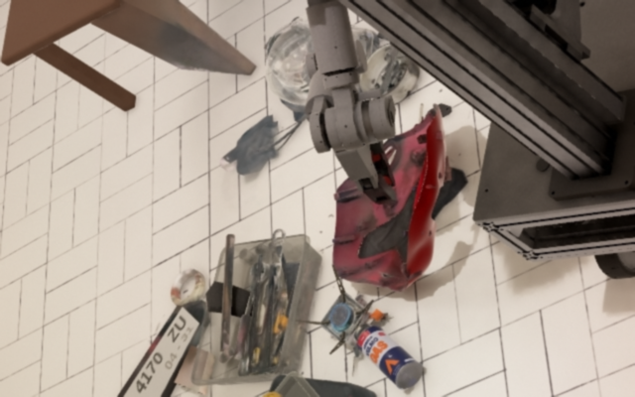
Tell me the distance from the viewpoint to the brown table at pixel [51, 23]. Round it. Around 4.3 m.
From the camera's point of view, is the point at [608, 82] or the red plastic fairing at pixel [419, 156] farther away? The red plastic fairing at pixel [419, 156], by depth.
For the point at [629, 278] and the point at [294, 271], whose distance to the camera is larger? The point at [294, 271] is further.
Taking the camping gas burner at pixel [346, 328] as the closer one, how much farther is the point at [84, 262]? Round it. Looks like 0.8 m.
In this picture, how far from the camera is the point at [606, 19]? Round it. It's 3.1 m away.
